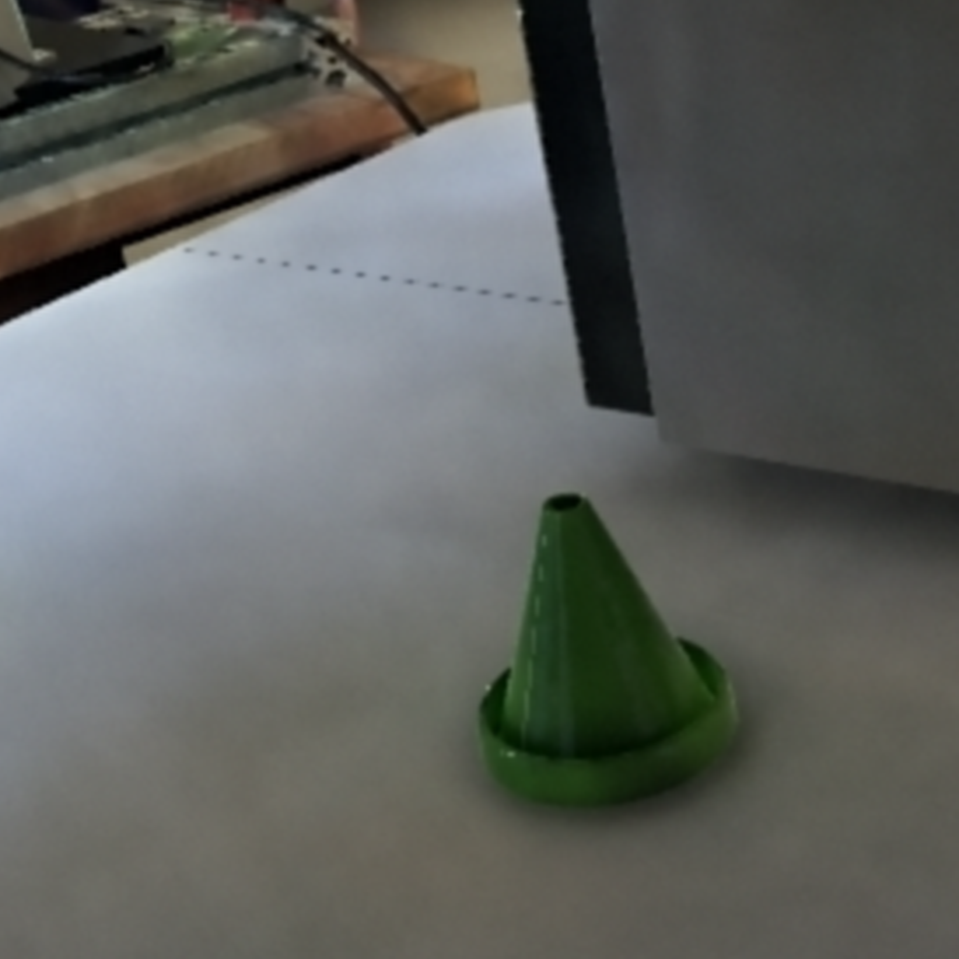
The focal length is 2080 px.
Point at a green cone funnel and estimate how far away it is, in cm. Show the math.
Pixel: (624, 694)
Edge pixels: (480, 753), (657, 610)
Span in pixels = sqrt((657 - 480)**2 + (753 - 610)**2) = 228 px
Actual span ~ 6.0 cm
Depth = focal length * actual span / span in pixels = 2080 * 6.0 / 228 = 54.7 cm
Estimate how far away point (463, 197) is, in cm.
104.0
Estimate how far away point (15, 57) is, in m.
1.15
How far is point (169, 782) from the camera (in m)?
0.58
